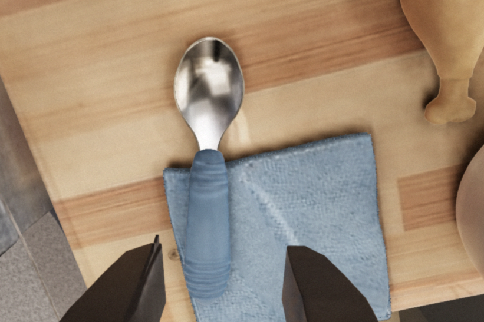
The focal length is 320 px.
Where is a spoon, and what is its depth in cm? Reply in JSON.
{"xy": [219, 73], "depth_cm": 15.0}
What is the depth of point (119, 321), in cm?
7.0
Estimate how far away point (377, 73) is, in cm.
15.2
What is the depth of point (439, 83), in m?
0.153
